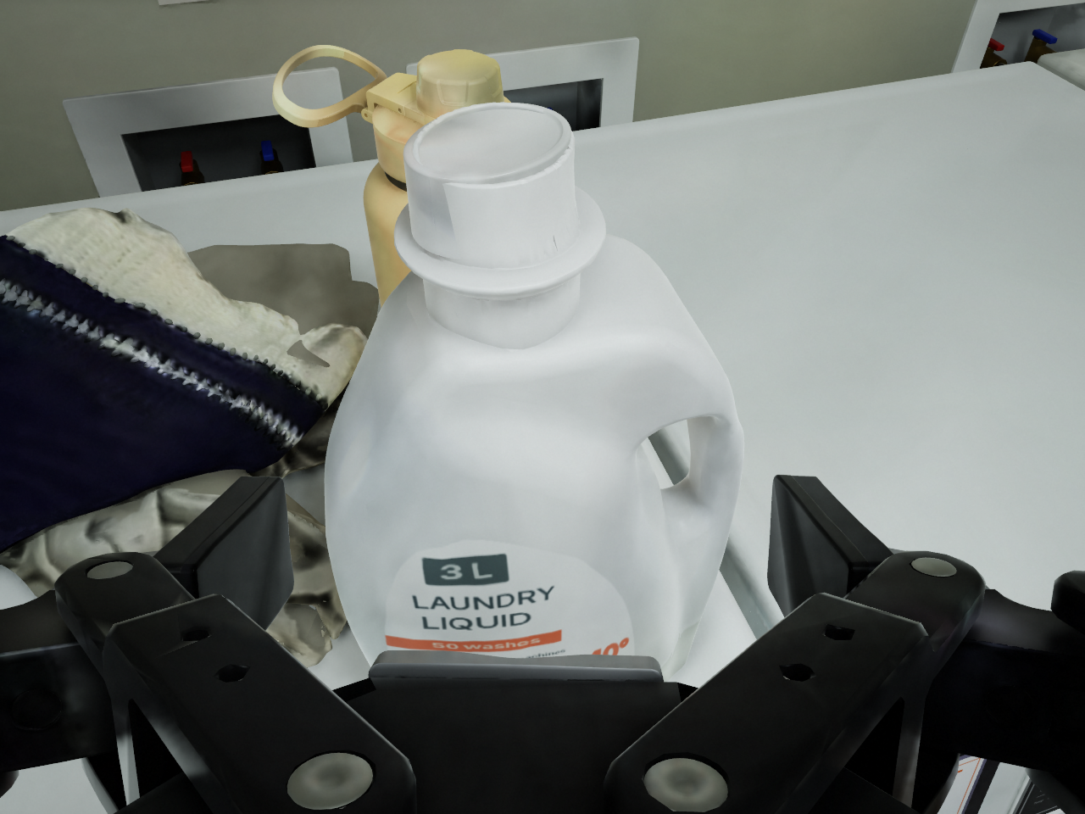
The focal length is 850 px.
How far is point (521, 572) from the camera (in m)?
0.324
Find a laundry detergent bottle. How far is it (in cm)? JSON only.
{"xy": [530, 556], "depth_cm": 31.9}
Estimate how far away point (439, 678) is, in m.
0.085
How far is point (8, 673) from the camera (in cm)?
9.7
